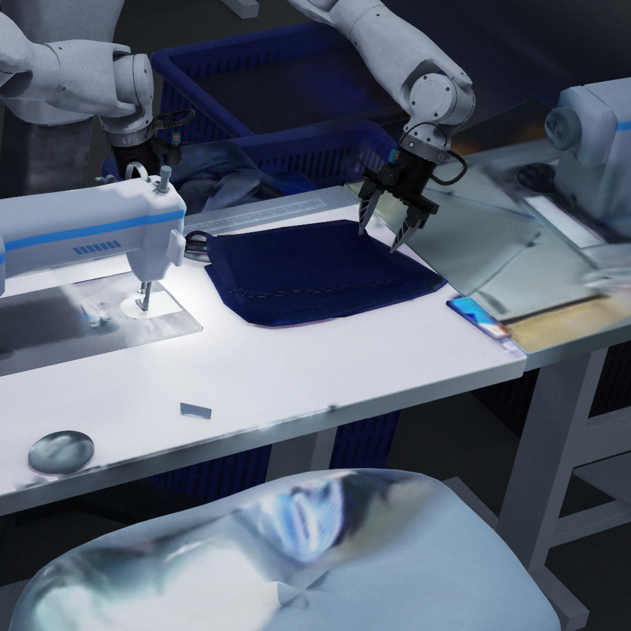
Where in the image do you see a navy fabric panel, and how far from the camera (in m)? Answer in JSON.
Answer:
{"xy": [277, 272], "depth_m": 3.375}

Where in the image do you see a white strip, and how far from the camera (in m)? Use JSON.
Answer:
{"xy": [570, 224], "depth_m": 3.708}

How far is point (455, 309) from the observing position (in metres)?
3.415

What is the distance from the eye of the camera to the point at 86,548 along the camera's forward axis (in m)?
2.904

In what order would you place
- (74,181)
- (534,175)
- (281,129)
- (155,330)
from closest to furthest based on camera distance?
(155,330)
(74,181)
(534,175)
(281,129)

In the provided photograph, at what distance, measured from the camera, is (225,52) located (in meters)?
4.646

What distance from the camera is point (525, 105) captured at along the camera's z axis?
4.792m

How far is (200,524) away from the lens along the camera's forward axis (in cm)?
299.0

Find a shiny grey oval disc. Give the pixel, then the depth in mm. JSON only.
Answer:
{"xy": [70, 452], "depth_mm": 2918}

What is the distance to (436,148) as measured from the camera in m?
3.360

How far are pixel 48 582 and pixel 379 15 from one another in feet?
3.704

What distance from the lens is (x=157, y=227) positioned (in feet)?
10.280

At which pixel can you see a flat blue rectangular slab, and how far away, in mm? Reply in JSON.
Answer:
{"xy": [496, 327], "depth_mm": 3385}

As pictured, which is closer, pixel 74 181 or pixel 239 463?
pixel 74 181

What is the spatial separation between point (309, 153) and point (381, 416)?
53.7 centimetres

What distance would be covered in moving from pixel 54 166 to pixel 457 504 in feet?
2.954

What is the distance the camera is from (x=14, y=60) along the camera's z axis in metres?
2.940

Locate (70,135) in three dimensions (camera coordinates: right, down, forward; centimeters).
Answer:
(-40.2, -29.6, 344.3)

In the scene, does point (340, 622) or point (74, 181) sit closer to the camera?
point (340, 622)

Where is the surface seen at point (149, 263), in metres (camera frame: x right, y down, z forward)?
(-0.251, -0.079, 3.177)

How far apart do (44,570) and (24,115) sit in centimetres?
85.3
